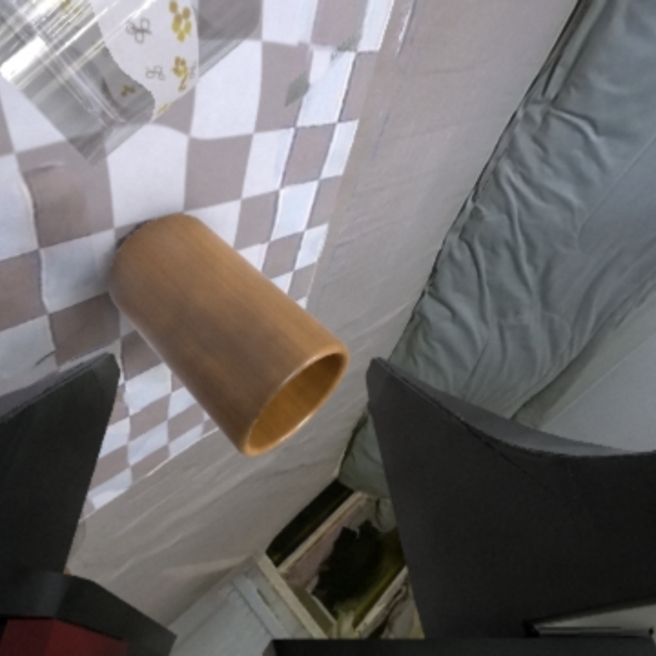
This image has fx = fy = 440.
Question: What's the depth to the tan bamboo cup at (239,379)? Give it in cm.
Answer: 18 cm

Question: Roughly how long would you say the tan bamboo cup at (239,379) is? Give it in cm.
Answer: 14 cm

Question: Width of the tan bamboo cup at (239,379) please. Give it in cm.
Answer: 7 cm

